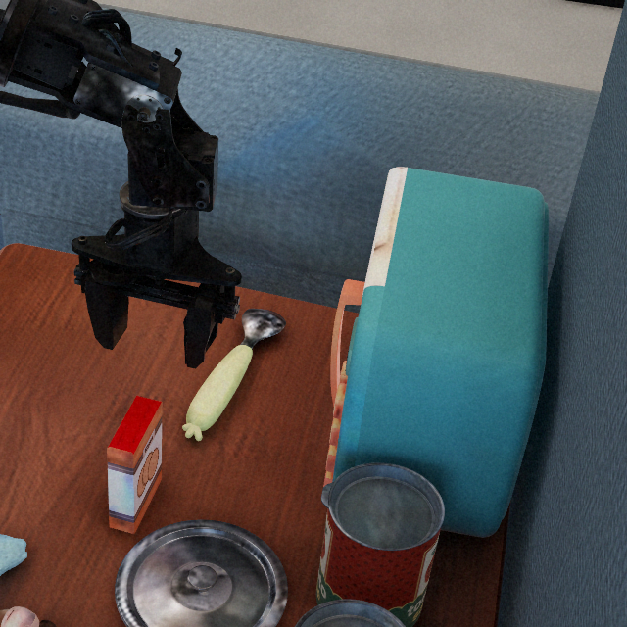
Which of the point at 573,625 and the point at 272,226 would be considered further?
the point at 272,226

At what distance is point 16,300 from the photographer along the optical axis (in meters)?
0.92

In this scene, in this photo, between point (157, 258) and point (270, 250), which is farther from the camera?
point (270, 250)

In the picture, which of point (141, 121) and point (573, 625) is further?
point (141, 121)

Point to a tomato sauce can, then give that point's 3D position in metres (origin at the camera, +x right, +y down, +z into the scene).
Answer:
[370, 565], at (0.031, 0.137, 0.668)

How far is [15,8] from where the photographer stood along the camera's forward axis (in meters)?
0.60

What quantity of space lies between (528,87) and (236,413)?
371 mm

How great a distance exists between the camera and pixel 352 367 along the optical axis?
693 mm

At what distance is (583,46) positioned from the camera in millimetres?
1244

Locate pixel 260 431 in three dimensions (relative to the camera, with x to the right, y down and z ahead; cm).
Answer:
(-3.6, 8.0, 83.3)

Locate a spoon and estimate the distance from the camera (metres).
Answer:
[214,396], 0.832 metres

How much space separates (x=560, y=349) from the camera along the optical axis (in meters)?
0.73

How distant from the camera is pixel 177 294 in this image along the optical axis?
71.8cm

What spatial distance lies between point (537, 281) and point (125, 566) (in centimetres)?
29.9

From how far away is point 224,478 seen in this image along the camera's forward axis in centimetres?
79.8

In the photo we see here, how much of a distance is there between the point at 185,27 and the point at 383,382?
0.46 meters

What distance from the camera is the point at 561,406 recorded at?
2.210 ft

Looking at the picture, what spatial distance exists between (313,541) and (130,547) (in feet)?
0.37

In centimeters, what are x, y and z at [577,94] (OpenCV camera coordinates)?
(21.3, -17.7, 99.4)
